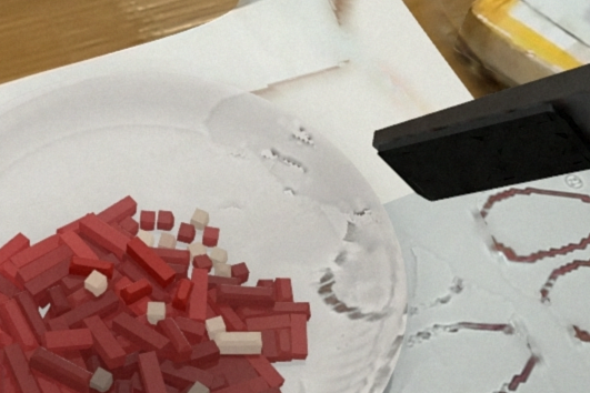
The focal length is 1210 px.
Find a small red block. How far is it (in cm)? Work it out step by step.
Location: (156, 265)
Endpoints: (129, 240), (171, 282)
Size in the image = √((171 - 129)² + (282 - 240)²) = 59 px
Physical size ≈ 2.1 cm
Depth = focal length · physical size / size in the image = 1210 · 2.1 / 59 = 43.1 cm
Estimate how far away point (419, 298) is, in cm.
45.1
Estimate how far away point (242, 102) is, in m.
0.472
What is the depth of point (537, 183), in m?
0.490
